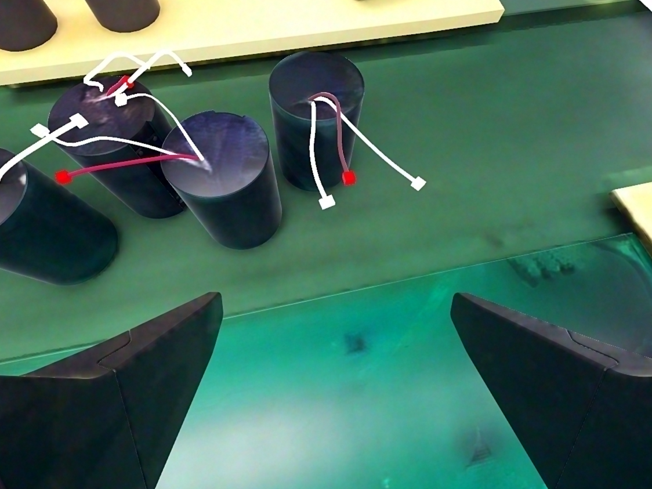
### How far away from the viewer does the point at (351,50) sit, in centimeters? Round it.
Close to 39 centimeters.

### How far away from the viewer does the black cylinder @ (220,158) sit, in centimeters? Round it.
Close to 20 centimeters.

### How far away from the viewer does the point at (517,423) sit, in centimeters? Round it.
Close to 8 centimeters.

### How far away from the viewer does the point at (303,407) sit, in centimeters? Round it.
Close to 22 centimeters.

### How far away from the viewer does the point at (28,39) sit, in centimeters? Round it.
Close to 31 centimeters.

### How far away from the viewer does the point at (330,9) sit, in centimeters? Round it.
Close to 36 centimeters.

